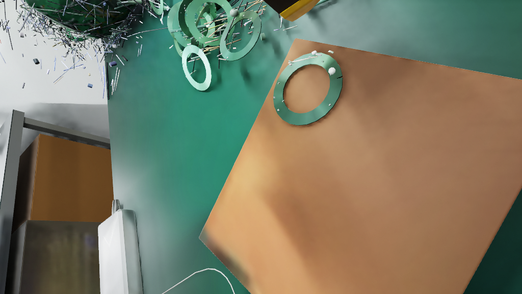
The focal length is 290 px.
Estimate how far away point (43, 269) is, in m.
1.12
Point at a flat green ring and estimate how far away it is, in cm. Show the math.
Location: (280, 82)
Endpoints: (288, 122), (327, 55)
Span in the image = √((327 - 288)² + (122 - 55)²) = 78 px
Real span ≈ 6.7 cm
Distance from the camera = focal length × real span / span in the image = 290 × 6.7 / 78 = 24.9 cm
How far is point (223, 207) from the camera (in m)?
0.28
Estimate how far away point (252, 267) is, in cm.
24.5
